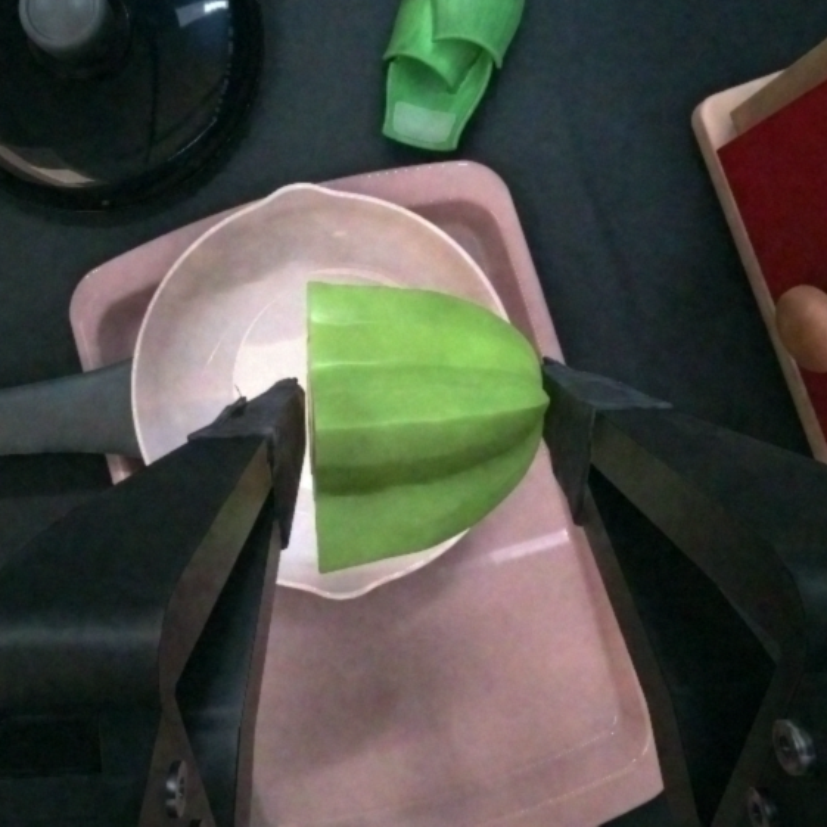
From the fingertips, the distance to the black round lid at (148, 33) comes to 169 mm.
From the fingertips, the distance to the husk leaf at (447, 58) comes to 147 mm.
